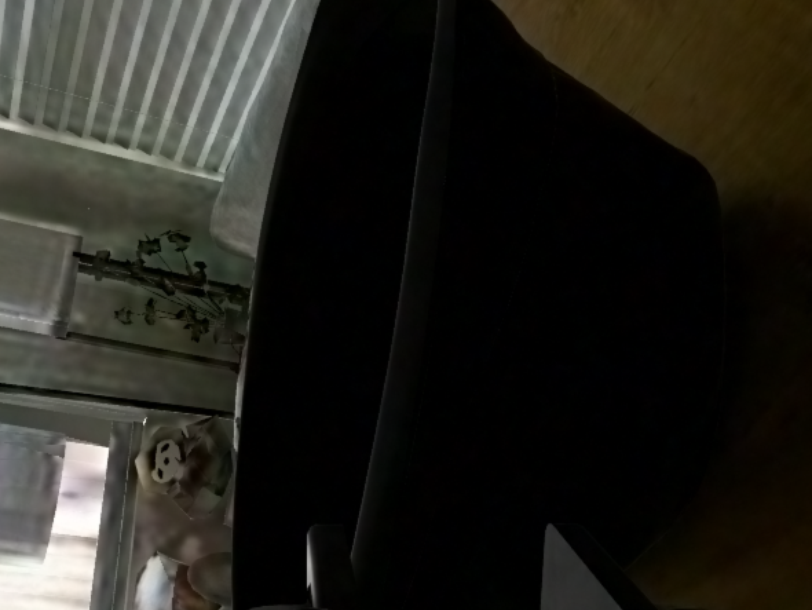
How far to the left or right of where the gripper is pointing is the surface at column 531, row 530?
4.4 cm right
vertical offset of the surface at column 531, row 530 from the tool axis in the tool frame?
2.9 cm down
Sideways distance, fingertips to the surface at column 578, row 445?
5.6 cm right
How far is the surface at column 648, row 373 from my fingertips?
12.5 cm
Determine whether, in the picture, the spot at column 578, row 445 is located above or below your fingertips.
above
